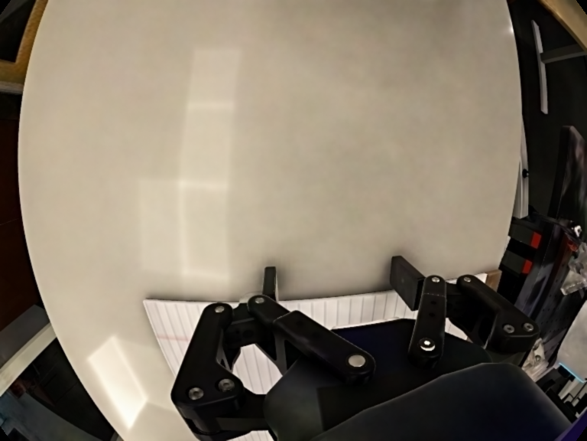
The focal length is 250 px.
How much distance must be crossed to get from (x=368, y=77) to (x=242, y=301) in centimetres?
14.7

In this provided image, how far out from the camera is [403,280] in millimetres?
140

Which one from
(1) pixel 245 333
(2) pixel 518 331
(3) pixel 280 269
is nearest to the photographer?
(2) pixel 518 331

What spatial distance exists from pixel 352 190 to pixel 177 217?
0.111 meters

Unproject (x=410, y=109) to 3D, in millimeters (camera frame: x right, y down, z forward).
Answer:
(74, -71, 134)

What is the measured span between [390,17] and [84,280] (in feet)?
1.027

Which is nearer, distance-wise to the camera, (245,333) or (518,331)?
(518,331)

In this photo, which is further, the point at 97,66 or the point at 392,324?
the point at 97,66

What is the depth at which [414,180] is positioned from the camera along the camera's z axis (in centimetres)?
14.6

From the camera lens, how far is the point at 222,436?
0.059 m

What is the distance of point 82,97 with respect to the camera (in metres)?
0.121

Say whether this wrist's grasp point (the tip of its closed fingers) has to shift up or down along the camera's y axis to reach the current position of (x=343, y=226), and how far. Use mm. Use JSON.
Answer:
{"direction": "up", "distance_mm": 30}

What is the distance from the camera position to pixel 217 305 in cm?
10.7

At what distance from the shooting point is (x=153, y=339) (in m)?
0.171

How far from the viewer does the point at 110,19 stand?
10.6 centimetres

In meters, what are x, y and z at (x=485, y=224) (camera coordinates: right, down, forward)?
(0.153, 0.003, 0.155)

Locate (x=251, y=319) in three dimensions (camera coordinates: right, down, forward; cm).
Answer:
(-1.9, 4.5, 10.6)

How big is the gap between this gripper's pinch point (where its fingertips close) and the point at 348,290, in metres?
0.019

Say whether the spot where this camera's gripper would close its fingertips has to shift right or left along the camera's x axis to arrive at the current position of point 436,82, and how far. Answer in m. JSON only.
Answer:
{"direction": "right", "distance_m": 0.068}

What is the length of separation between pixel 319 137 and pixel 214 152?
0.206ft

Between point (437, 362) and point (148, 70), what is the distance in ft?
0.694

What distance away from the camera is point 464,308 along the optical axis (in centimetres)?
10.6

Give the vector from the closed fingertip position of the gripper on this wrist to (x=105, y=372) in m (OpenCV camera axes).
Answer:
(-0.242, 0.139, 0.016)

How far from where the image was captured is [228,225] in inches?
5.86

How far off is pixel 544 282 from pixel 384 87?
382 millimetres

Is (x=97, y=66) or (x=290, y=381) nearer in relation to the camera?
(x=290, y=381)

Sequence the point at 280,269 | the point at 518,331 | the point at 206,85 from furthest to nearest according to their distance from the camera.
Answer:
1. the point at 280,269
2. the point at 206,85
3. the point at 518,331
